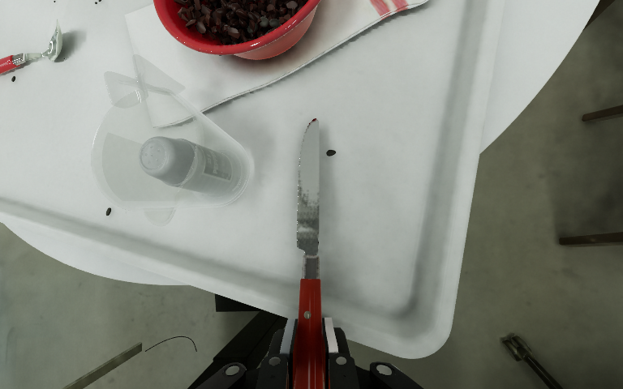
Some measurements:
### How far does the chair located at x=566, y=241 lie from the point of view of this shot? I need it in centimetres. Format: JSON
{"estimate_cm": 73.7}

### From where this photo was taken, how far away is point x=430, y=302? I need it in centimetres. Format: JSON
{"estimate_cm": 16.1}

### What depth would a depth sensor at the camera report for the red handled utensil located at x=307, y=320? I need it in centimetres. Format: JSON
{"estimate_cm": 13.9}

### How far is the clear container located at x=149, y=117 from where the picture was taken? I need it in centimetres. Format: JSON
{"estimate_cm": 17.0}

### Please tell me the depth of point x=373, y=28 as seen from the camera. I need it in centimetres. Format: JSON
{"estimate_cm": 21.0}

